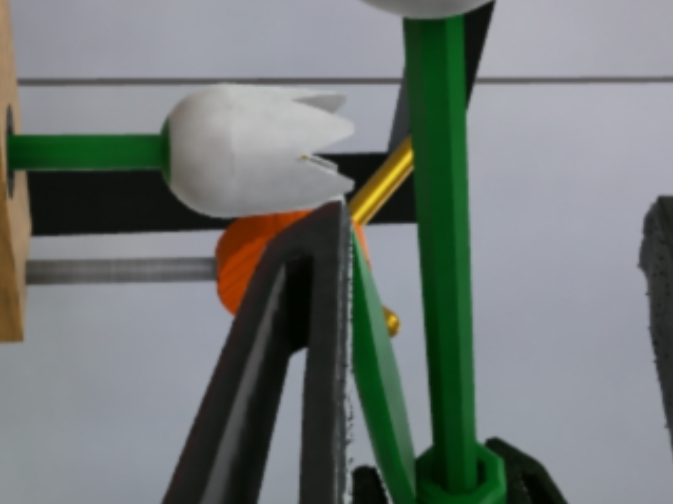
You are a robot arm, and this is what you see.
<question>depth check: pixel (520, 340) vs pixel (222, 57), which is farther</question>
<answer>pixel (520, 340)</answer>
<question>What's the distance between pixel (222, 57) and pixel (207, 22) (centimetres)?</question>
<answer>1.9 centimetres</answer>
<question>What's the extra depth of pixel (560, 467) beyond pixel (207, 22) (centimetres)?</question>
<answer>26.6 centimetres</answer>
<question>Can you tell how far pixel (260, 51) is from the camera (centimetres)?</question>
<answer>52.1 centimetres</answer>
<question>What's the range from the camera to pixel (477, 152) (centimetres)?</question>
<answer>57.9 centimetres</answer>
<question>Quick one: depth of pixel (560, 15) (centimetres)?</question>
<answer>53.3 centimetres</answer>
